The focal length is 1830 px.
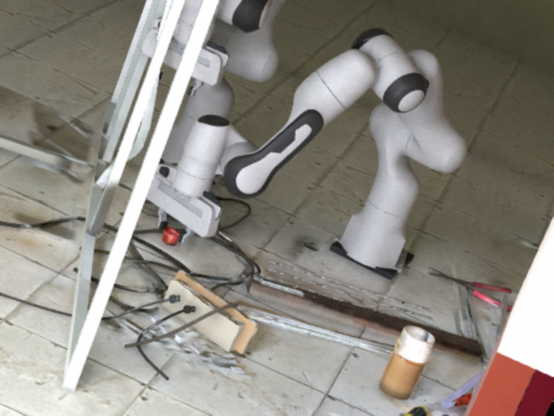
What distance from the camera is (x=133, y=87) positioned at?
4.321 metres

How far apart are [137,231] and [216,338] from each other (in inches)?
18.61

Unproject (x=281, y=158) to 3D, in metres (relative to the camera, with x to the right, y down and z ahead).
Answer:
(0.011, -0.108, 4.015)

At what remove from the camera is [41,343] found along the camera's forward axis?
3.482 meters

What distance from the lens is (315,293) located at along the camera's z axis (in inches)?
165.89

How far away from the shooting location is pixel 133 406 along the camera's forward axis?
3.386m

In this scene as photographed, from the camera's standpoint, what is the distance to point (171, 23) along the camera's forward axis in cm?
380.3

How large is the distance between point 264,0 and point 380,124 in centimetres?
43.8

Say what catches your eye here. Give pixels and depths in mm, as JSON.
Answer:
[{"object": "dark brown beam", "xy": [338, 313], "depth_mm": 4100}, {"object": "brown container", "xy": [404, 373], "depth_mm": 3816}, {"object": "red handled tin snips", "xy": [486, 285], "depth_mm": 4643}]

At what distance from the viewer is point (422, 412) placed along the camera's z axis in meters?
3.756

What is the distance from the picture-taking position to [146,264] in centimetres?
398.1

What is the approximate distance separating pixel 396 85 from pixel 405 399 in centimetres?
70.8

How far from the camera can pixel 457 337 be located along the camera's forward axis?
4.199 m

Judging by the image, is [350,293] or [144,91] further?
[350,293]

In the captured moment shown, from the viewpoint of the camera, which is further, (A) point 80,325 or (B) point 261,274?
(B) point 261,274

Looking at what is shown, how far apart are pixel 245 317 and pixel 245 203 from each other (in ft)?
2.811

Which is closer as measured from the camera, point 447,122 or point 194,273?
point 194,273

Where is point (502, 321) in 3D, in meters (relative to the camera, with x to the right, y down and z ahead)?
(0.548, 0.275, 4.440)
